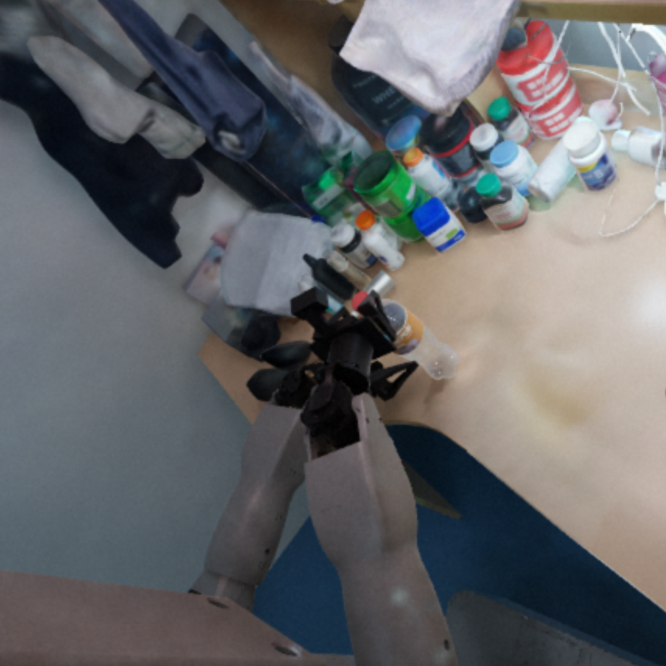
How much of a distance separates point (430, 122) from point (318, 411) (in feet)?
2.286

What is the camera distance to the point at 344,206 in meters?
1.289

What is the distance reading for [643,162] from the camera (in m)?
0.926

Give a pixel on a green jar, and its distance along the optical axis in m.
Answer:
(378,170), 1.093 m

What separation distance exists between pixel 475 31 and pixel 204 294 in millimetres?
1021

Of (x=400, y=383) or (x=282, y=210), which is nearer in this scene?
(x=400, y=383)

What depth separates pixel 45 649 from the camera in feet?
1.358

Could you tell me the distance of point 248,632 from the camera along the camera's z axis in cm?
60.7

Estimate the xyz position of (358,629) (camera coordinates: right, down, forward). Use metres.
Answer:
(0.027, 0.306, 0.599)

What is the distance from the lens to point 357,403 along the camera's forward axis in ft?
2.215

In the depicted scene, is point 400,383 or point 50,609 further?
point 400,383

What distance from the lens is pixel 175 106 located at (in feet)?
4.032

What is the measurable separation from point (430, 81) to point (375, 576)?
52.6 centimetres

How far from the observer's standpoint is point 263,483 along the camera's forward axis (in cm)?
93.3

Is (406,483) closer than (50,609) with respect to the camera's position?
No

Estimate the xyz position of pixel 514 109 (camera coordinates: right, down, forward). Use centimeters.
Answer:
(33.4, -40.9, 106.5)

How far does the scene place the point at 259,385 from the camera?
1.219m

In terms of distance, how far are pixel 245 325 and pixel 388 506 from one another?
81.2 cm
